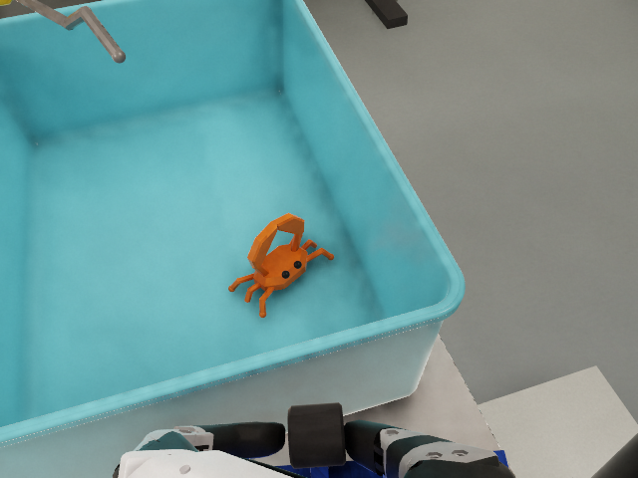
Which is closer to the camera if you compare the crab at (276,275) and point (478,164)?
Between the crab at (276,275) and point (478,164), the one closer to the camera is the crab at (276,275).

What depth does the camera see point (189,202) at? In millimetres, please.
Point (189,202) sits 417 mm from the camera.

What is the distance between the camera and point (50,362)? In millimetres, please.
The z-distance from the camera to point (50,362) is 338 mm.

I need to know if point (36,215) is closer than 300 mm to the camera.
No

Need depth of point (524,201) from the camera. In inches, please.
The camera is separated from point (524,201) by 55.4 in.

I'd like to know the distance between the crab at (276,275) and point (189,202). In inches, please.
Measured point to point, the crab at (276,275) and point (189,202) are 4.0 in apart.

